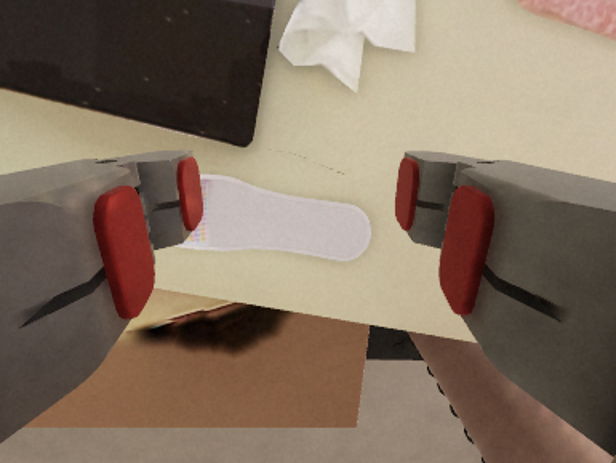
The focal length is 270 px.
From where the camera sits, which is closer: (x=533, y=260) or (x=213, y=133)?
(x=533, y=260)

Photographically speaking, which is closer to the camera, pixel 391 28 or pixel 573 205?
pixel 573 205

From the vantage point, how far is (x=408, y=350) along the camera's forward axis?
0.95 metres

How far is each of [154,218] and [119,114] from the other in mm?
133

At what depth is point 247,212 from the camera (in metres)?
0.28

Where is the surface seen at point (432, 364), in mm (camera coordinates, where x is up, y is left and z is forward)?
(-288, -273, 613)

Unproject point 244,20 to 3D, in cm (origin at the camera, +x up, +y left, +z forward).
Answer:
(16.9, 5.1, 21.3)

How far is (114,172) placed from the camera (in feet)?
0.22

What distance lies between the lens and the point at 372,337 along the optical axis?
0.93 metres

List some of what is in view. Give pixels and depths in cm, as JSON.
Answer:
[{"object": "crumpled white tissue", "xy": [367, 0], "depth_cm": 21.1}, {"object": "white insole", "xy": [258, 225], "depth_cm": 28.5}]

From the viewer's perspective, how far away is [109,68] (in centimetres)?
17.4

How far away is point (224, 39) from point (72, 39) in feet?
0.32

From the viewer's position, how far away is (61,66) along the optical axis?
0.16 metres

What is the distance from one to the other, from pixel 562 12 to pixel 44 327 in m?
0.39

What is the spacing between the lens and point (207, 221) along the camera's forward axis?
0.923ft

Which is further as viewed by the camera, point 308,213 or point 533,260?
point 308,213

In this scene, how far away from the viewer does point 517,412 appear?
429mm

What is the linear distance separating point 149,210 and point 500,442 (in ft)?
1.87
